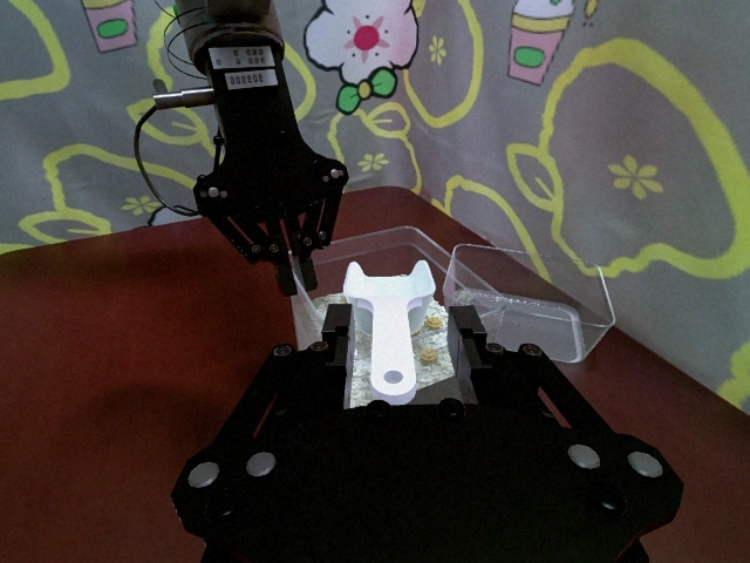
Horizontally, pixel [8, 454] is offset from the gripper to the left.
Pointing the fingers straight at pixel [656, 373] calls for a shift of twenty-three centimetres to the right and fifteen centimetres down.
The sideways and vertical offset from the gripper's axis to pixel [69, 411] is twenty-four centimetres to the left and fifteen centimetres down.
